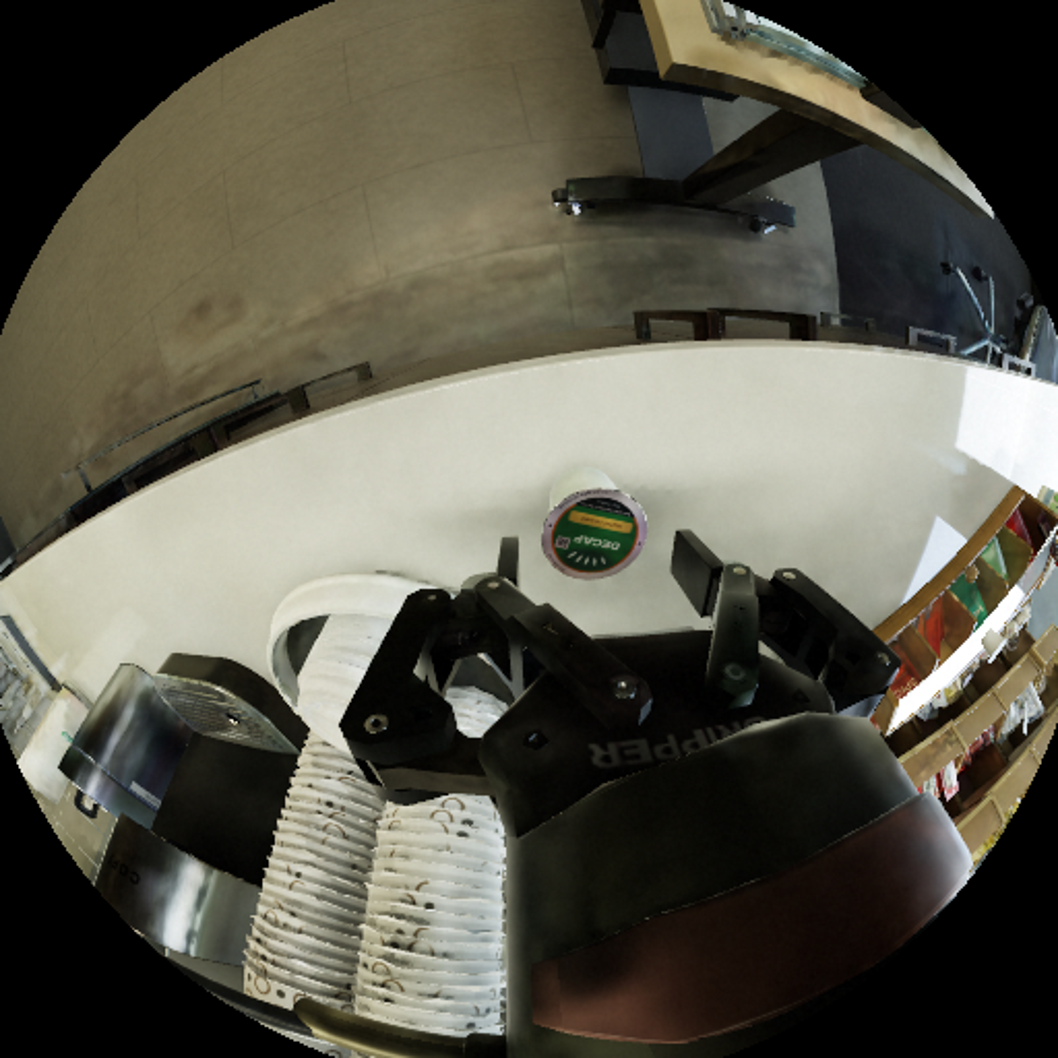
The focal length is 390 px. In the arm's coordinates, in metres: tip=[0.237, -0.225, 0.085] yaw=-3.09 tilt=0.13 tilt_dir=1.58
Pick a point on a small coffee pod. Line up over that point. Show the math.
Small coffee pod: at (579, 511)
Spot straight below the gripper: (591, 534)
Offset right in the picture ≈ -0.005 m
Offset up in the picture ≈ 0.012 m
Picture right, in the arm's axes = (cos(yaw), sin(yaw)) = (cos(-3.09), sin(-3.09)) = (-0.999, -0.052)
Picture up, in the arm's axes = (-sin(yaw), cos(yaw)) = (0.052, -0.999)
Move = offset right * picture right + offset up * picture up = -0.005 * (-0.999, -0.052) + 0.012 * (0.052, -0.999) = (0.006, -0.012) m
Goal = tip + move = (0.237, -0.225) + (0.006, -0.012) = (0.243, -0.237) m
Length of the move = sqrt(0.006^2 + (-0.012)^2) = 0.013 m
Lined up to begin with (within 0.02 m)? 0.013 < 0.02, so yes
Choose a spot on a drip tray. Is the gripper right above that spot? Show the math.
Drip tray: at (207, 703)
Spot straight below the gripper: (591, 534)
Offset right in the picture ≈ -0.373 m
Offset up in the picture ≈ -0.198 m
Picture right, in the arm's axes = (cos(yaw), sin(yaw)) = (cos(-3.09), sin(-3.09)) = (-0.999, -0.052)
Picture up, in the arm's axes = (-sin(yaw), cos(yaw)) = (0.052, -0.999)
Move = offset right * picture right + offset up * picture up = -0.373 * (-0.999, -0.052) + (-0.198) * (0.052, -0.999) = (0.362, 0.217) m
Goal = tip + move = (0.237, -0.225) + (0.362, 0.217) = (0.599, -0.008) m
Length of the move = sqrt(0.362^2 + 0.217^2) = 0.422 m
Lined up (within 0.02 m)? 0.422 >= 0.02, so no
